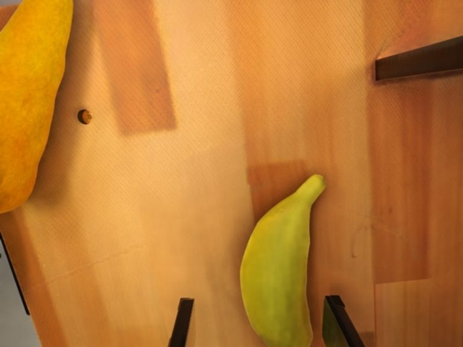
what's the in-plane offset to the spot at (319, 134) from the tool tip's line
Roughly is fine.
Right: 1in and up: 3in.
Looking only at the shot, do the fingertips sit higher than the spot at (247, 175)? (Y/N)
N.
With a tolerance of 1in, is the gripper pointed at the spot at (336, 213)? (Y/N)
N.
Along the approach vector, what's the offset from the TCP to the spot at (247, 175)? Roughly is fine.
1in.
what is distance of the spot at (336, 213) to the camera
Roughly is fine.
6in.
